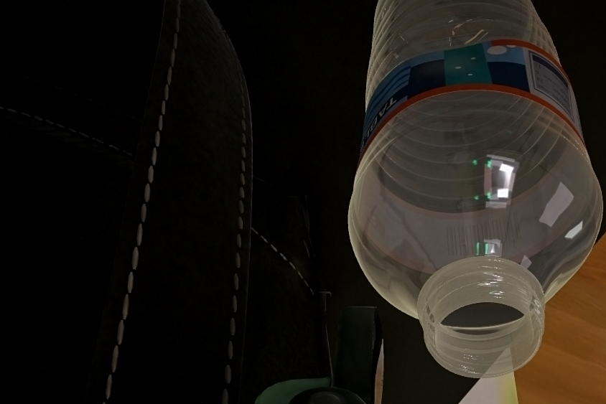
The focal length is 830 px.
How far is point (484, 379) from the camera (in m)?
0.764
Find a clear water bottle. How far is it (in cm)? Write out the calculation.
Pixel: (488, 188)
Edges: (353, 189), (600, 189)
Size in the image = 600 − 353 = 247 px
Actual size ≈ 6.2 cm
Depth = focal length × actual size / size in the image = 830 × 6.2 / 247 = 20.8 cm
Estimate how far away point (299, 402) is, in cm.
11.7
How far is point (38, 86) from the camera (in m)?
0.358
